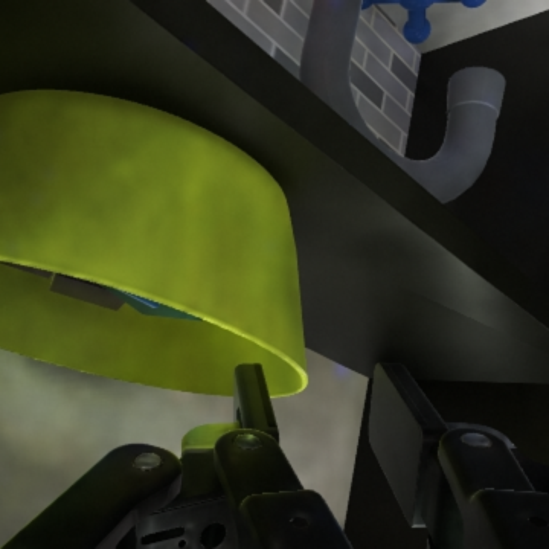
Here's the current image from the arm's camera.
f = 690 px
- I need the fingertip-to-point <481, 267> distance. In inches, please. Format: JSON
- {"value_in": 3.0}
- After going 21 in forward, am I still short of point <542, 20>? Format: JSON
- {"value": false}
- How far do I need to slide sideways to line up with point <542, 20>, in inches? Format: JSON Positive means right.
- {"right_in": 6.5}
